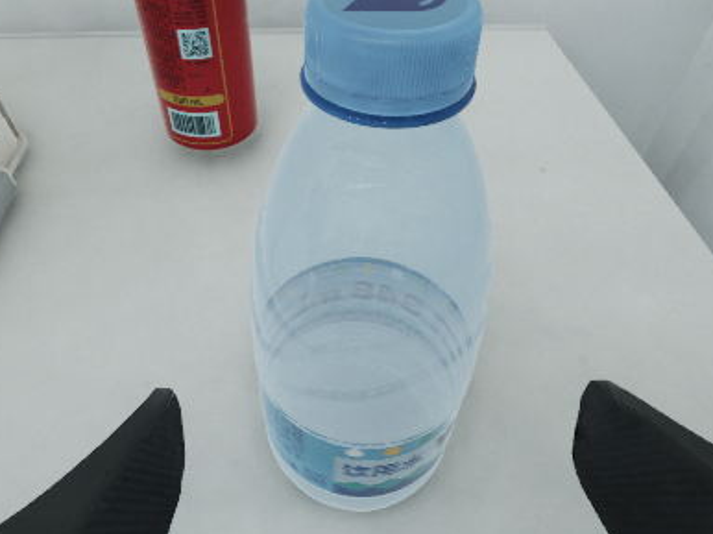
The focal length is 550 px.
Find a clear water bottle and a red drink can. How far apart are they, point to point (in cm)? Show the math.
Clear water bottle: at (364, 433), depth ≈ 13.6 cm
Red drink can: at (194, 28), depth ≈ 26.6 cm
Difference in the image plane ≈ 16.7 cm
Depth difference = 26.6 − 13.6 = 13.0 cm
Total distance = √(difference in the image plane² + depth difference²) = √(16.7² + 13.0²) = 21.2 cm
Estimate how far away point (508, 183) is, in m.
0.310
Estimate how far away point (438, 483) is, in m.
0.193
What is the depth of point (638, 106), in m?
0.513
